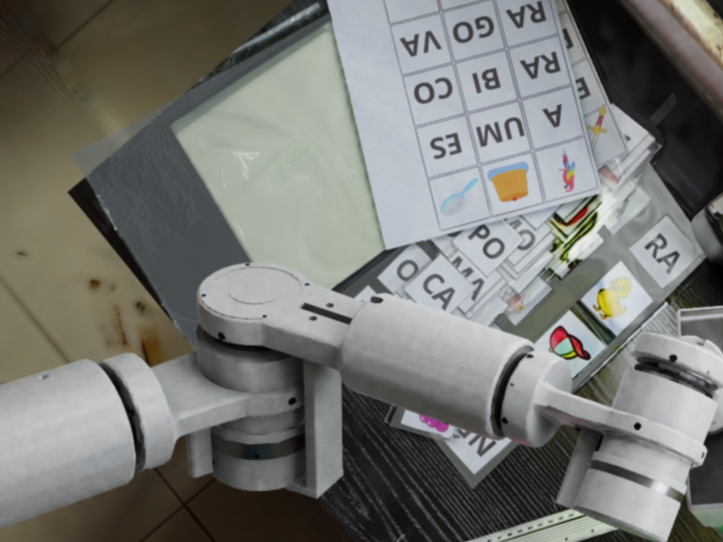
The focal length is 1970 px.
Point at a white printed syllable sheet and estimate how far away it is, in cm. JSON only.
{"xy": [388, 17], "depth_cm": 187.4}
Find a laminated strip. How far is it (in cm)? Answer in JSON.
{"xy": [654, 247], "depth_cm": 183.5}
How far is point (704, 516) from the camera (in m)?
1.509
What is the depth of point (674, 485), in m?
1.281
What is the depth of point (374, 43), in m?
1.872
